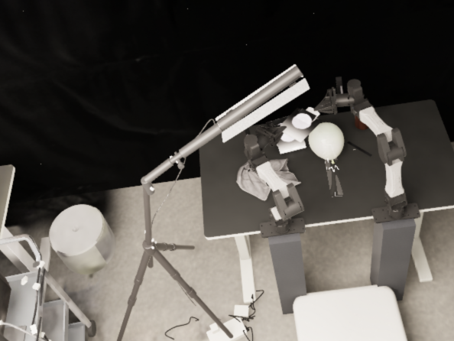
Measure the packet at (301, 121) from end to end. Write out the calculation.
Actual size: about 14.7 cm
Edge pixels: (288, 135), (311, 112)
Size in the image = sqrt((311 - 288)^2 + (135 - 112)^2) = 33 px
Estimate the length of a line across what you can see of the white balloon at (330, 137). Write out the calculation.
Actual size: about 16.6 cm
Edge pixels: (315, 153), (340, 128)
Size in the image = sqrt((340 - 315)^2 + (153 - 128)^2) = 35 px
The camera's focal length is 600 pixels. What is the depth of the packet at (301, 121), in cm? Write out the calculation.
Distance = focal length * actual size / size in the image = 600 * 14.7 / 33 = 267.3 cm
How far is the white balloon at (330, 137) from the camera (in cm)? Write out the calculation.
Distance = focal length * actual size / size in the image = 600 * 16.6 / 35 = 284.6 cm
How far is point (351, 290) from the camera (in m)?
3.06
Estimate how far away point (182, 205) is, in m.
3.81
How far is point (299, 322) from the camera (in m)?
3.00
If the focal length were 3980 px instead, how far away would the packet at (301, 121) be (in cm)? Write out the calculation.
Distance = focal length * actual size / size in the image = 3980 * 14.7 / 33 = 1772.9 cm
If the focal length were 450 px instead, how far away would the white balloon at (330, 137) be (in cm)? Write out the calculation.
Distance = focal length * actual size / size in the image = 450 * 16.6 / 35 = 213.4 cm
